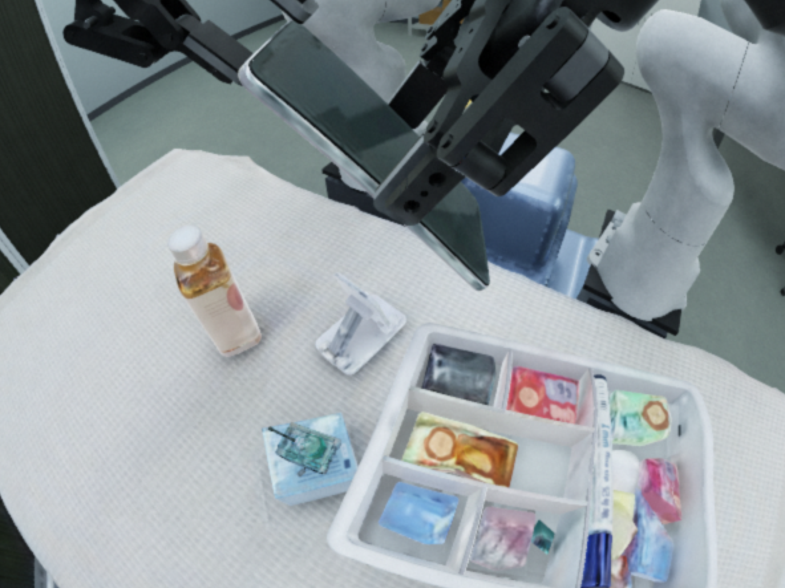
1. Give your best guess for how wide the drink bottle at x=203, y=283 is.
5.9 centimeters
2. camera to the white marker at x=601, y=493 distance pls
14.8 centimeters
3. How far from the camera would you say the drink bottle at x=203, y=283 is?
38.3 centimeters
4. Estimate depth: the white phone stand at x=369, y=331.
48.4 centimeters
